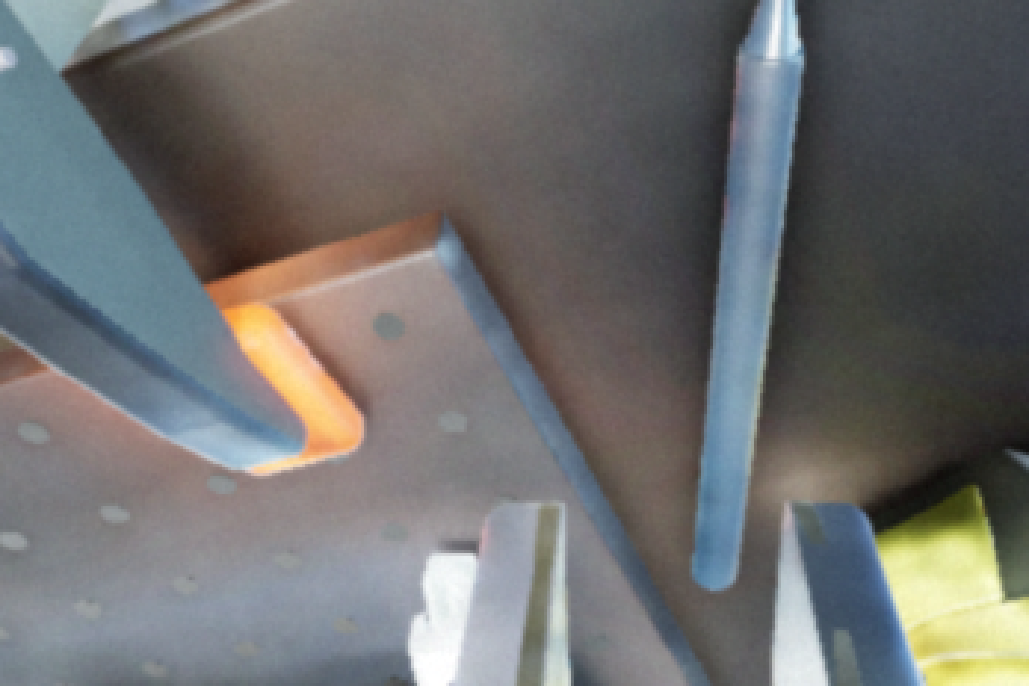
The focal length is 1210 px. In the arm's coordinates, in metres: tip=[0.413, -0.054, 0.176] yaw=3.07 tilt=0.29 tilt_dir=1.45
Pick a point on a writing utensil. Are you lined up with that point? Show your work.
Writing utensil: at (749, 246)
Going straight down, the gripper lands at: (656, 21)
Gap right in the picture ≈ 0.017 m
Gap up in the picture ≈ -0.036 m
Picture right, in the arm's axes = (cos(yaw), sin(yaw)) = (cos(3.07), sin(3.07)) = (-0.997, 0.072)
Picture up, in the arm's axes = (-sin(yaw), cos(yaw)) = (-0.072, -0.997)
Move = gap right × picture right + gap up × picture up = 0.017 × (-0.997, 0.072) + (-0.036) × (-0.072, -0.997) = (-0.014, 0.037) m
Goal = tip + move = (0.413, -0.054) + (-0.014, 0.037) = (0.399, -0.017) m
Length of the move = √((-0.014)² + 0.037²) = 0.040 m
Lined up (within 0.02 m)? 0.040 ≥ 0.02, so no
